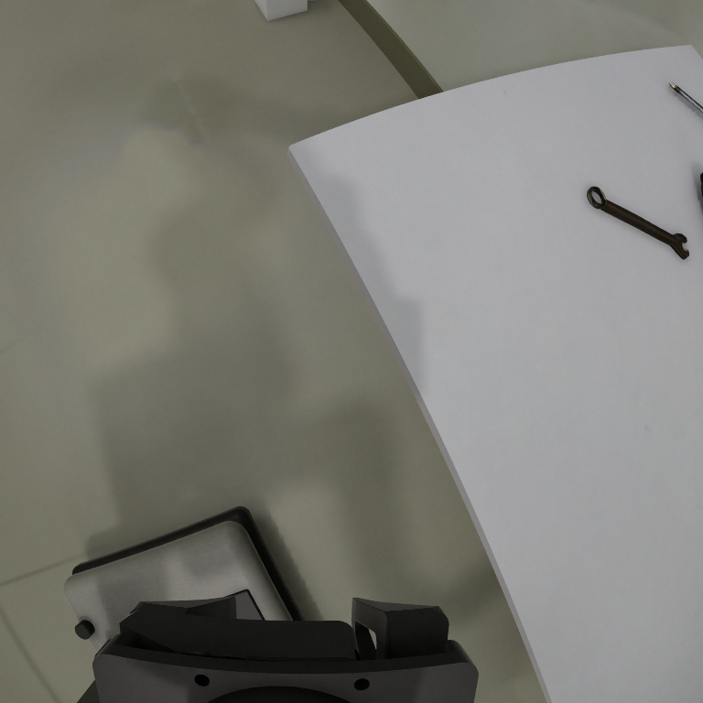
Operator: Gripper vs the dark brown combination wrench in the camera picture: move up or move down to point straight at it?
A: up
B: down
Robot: A: up
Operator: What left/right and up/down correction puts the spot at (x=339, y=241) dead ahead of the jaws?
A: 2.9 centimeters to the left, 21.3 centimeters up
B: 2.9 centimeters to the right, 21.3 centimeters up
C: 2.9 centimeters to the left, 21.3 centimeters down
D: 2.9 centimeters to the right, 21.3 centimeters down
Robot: B: 2.9 centimeters to the right, 21.3 centimeters up
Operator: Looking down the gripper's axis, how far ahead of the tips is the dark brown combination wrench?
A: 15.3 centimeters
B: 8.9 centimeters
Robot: B: 8.9 centimeters
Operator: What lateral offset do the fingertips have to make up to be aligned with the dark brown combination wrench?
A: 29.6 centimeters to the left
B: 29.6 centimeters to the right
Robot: B: 29.6 centimeters to the right
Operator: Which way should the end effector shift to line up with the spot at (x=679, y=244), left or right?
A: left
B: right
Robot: B: right
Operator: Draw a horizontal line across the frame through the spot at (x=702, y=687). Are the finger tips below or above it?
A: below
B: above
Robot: B: above
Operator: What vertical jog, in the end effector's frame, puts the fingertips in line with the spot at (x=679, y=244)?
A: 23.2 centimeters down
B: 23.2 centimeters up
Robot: B: 23.2 centimeters up
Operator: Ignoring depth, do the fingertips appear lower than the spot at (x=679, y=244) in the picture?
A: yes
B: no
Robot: A: yes
